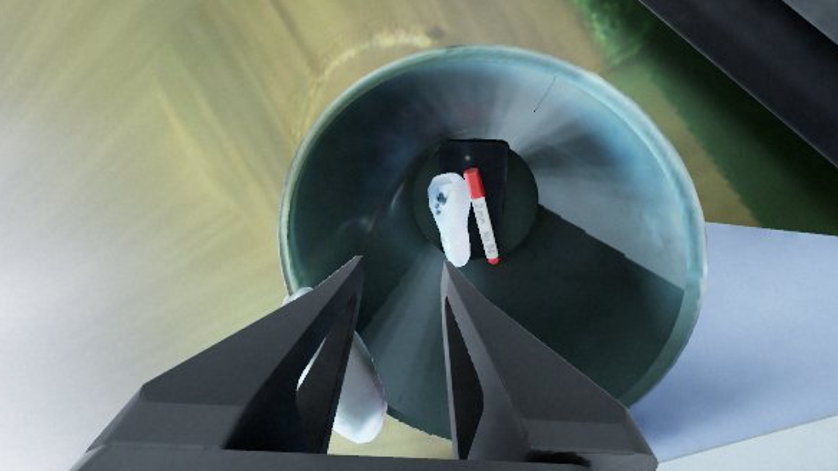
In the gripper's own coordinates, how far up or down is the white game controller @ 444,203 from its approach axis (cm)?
down by 6.6 centimeters
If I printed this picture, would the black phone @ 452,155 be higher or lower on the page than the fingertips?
higher
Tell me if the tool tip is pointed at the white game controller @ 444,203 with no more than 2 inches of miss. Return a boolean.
false
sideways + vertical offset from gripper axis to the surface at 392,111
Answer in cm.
left by 1.3 centimeters, up by 5.0 centimeters
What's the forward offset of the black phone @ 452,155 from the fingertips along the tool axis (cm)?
24.4 centimeters
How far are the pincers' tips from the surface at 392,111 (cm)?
12.4 centimeters
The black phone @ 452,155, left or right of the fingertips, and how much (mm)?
right by 50 millimeters
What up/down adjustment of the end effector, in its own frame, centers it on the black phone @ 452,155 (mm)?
down by 25 millimeters
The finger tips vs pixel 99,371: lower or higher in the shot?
higher
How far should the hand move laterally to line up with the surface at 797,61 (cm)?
right by 31.1 centimeters
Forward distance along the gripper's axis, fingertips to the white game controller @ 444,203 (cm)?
19.1 centimeters
